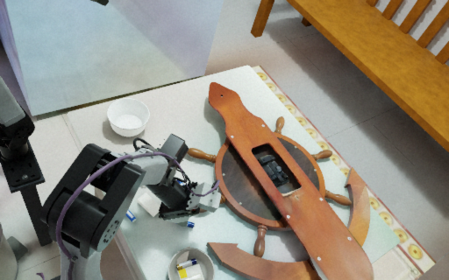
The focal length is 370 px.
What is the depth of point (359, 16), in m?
2.188
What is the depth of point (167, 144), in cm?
81.4
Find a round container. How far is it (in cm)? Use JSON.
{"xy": [204, 260], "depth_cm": 89.2}
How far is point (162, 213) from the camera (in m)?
0.855
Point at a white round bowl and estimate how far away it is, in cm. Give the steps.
Location: (124, 116)
Edge pixels: (108, 117), (149, 117)
Size in the image = 149 - 108 = 41 px
Real size ≈ 11.9 cm
Distance from the camera = focal length × real size / size in the image = 370 × 11.9 / 41 = 107.4 cm
